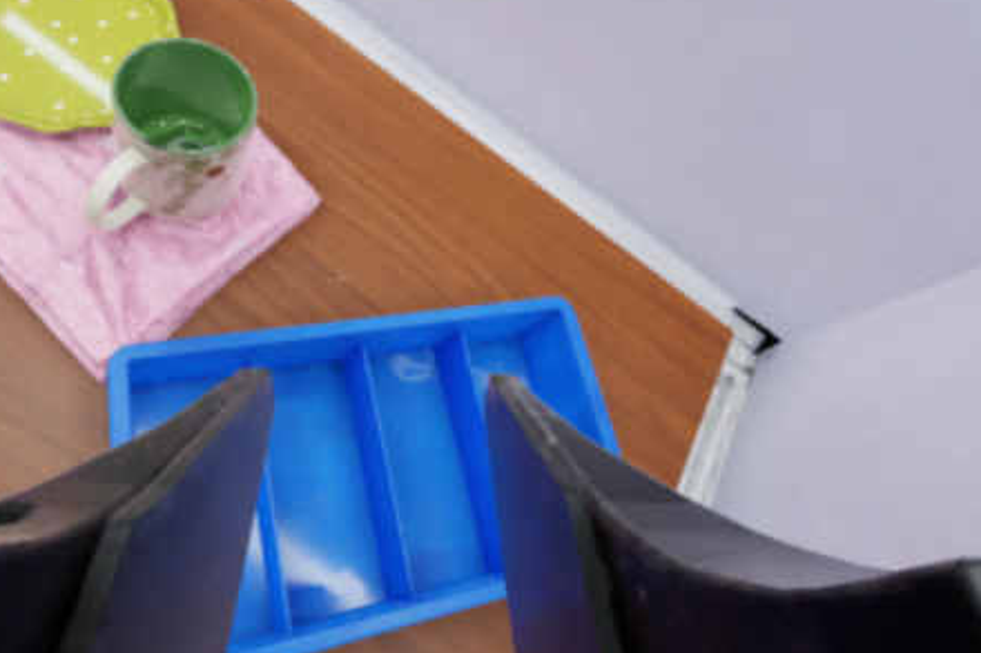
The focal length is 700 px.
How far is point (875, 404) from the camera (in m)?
0.586
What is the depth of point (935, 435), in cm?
51.3
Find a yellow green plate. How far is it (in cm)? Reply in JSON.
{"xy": [50, 25], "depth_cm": 61.1}
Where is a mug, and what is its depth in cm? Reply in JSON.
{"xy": [190, 183], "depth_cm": 52.4}
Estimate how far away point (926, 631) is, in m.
0.033
